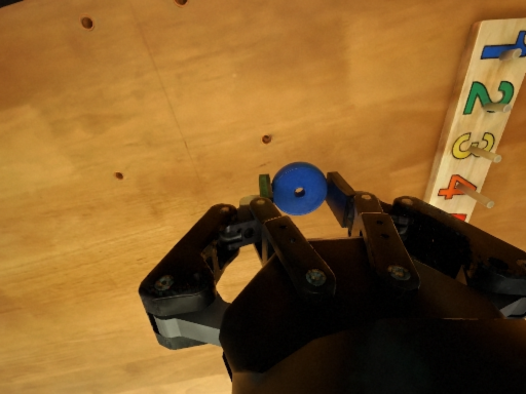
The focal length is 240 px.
the wooden peg board seen at (491, 42) ahead of fingertips along the tool axis = 7.5 cm
vertical error from the gripper axis to the wooden peg board seen at (491, 42), wrist view = up by 9.3 cm
the wooden peg board seen at (491, 42) horizontal side vs hand = right
